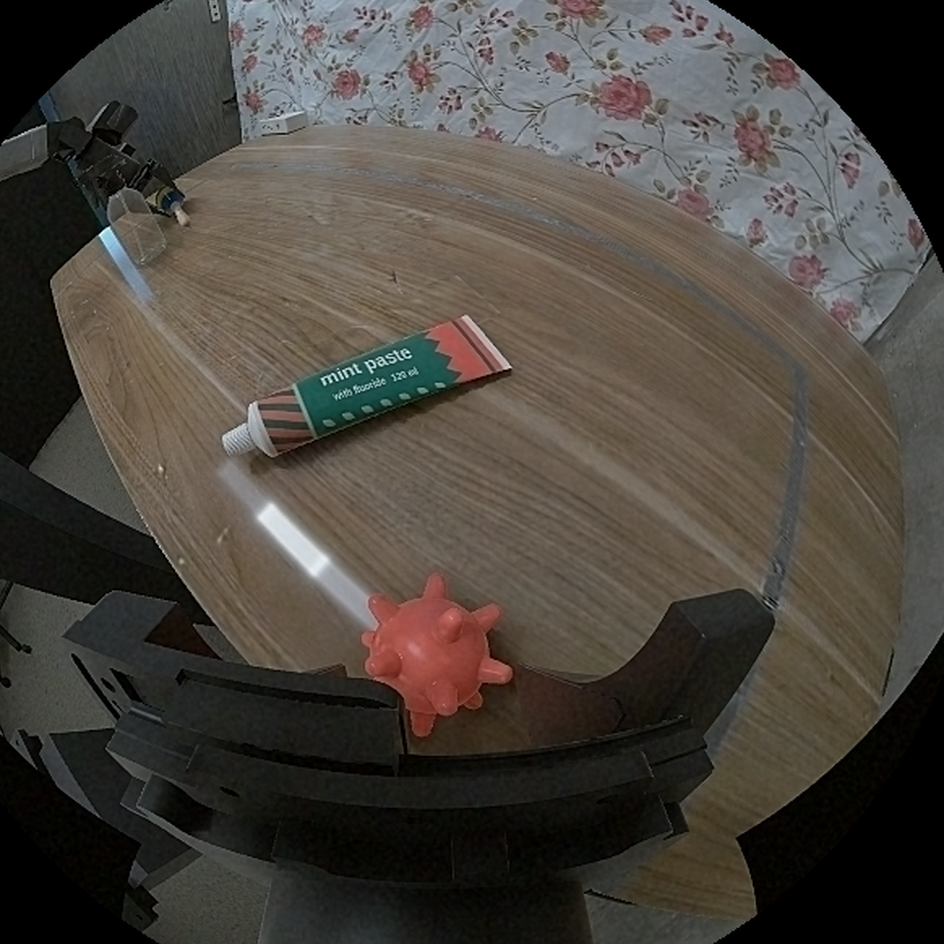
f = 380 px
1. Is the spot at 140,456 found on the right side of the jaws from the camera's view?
No
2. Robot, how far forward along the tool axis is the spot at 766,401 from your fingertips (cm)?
13.4
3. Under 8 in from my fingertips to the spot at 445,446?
Yes
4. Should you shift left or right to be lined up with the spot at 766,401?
right
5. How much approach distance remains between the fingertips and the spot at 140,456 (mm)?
114
